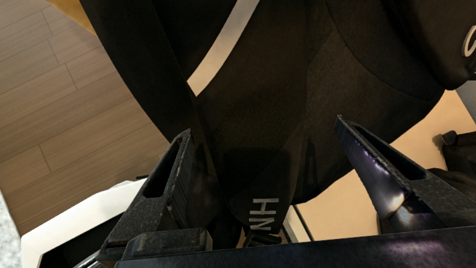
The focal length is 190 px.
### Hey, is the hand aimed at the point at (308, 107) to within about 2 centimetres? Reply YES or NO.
NO.

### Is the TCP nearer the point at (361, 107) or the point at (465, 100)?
The point at (361, 107).

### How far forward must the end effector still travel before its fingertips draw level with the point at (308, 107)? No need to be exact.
Around 5 centimetres.

